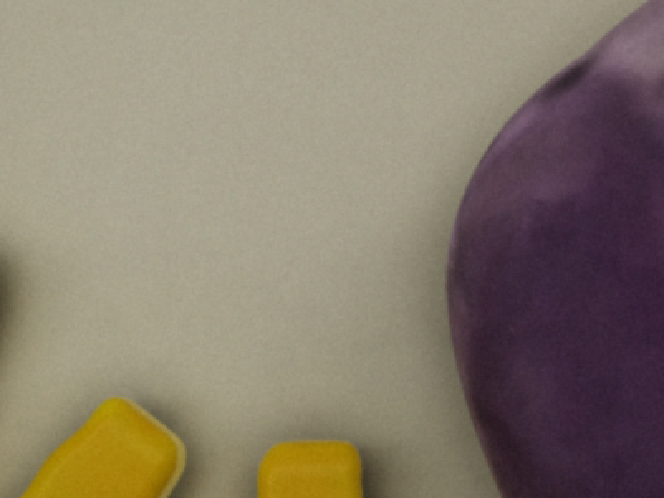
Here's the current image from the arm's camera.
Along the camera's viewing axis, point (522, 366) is 13.7 cm out.
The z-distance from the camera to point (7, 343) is 17.9 cm.
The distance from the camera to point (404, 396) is 17.8 cm.
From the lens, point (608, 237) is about 13.2 cm away.
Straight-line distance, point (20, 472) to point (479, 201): 6.7 cm.
